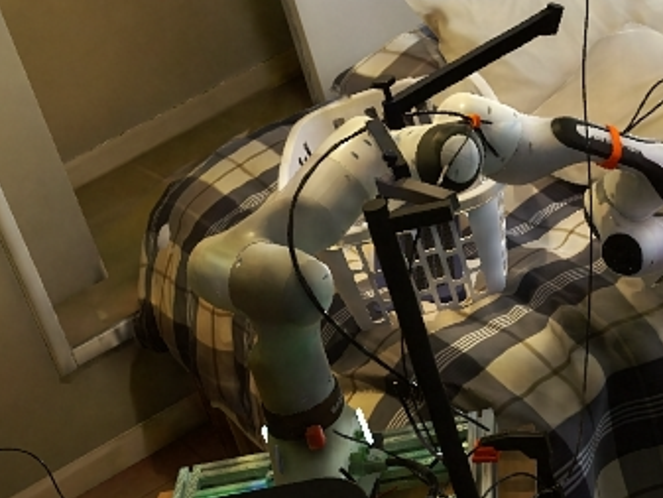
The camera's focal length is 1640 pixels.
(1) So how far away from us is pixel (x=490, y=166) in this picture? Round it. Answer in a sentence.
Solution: The image puts pixel (x=490, y=166) at a depth of 2.5 m.
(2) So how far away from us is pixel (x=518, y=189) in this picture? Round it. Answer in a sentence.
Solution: The image puts pixel (x=518, y=189) at a depth of 3.3 m.
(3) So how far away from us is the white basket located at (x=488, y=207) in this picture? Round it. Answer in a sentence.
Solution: The image puts the white basket located at (x=488, y=207) at a depth of 2.8 m.
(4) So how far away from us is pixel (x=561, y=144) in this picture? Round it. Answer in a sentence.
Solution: The image puts pixel (x=561, y=144) at a depth of 2.5 m.
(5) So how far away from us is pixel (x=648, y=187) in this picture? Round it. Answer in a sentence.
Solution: The image puts pixel (x=648, y=187) at a depth of 2.6 m.
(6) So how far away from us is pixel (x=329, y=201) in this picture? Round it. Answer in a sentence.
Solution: The image puts pixel (x=329, y=201) at a depth of 2.3 m.
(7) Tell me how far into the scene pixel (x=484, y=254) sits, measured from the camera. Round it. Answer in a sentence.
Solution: The camera is separated from pixel (x=484, y=254) by 2.8 m.
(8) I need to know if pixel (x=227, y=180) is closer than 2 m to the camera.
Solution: Nope.
